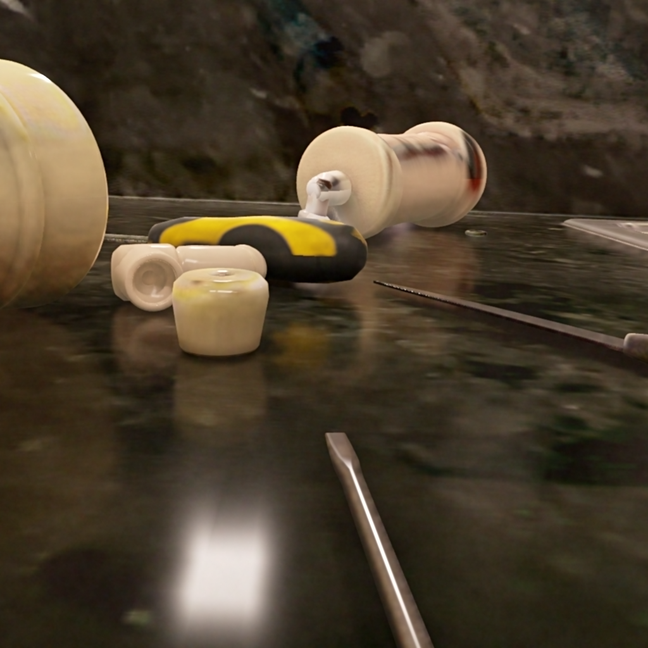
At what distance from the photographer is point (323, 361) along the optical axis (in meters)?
0.149

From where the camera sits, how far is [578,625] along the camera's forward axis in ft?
0.224

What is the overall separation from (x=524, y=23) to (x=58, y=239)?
1.513 feet

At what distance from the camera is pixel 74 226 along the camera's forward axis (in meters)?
0.158

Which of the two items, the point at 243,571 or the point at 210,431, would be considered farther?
the point at 210,431

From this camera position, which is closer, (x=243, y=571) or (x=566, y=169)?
(x=243, y=571)

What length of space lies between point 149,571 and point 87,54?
516mm

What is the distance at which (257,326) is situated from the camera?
0.490 feet

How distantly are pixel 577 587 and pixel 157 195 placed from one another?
19.89 inches

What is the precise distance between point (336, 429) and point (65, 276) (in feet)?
0.298

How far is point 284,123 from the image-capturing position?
20.48 inches

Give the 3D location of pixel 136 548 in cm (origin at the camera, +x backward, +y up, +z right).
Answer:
(-7.8, -2.7, -2.2)

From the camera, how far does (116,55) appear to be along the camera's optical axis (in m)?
0.505

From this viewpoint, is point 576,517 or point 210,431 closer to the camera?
point 576,517

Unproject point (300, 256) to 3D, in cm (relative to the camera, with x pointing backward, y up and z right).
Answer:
(-21.4, 2.2, -0.8)

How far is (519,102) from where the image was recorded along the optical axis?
0.519 meters

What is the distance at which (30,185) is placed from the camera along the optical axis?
0.143m
